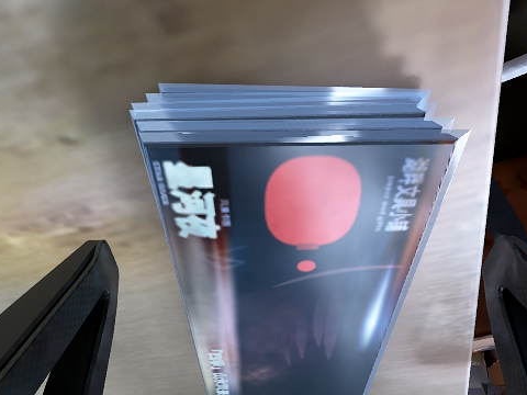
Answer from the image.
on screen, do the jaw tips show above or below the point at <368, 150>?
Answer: Below.
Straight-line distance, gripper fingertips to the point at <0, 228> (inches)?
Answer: About 5.0 inches.
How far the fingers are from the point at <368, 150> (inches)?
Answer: About 1.3 inches.
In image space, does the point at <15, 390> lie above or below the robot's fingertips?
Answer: Below.
